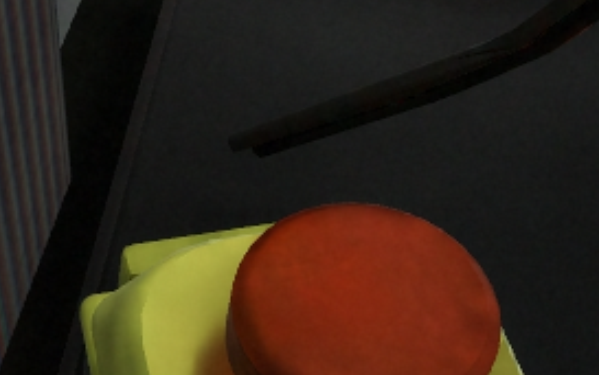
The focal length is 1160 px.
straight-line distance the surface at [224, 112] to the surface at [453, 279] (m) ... 0.16
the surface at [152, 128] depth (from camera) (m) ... 0.34
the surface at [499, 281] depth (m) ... 0.31
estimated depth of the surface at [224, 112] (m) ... 0.34
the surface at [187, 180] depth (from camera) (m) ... 0.33
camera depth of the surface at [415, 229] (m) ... 0.20
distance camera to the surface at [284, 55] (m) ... 0.36
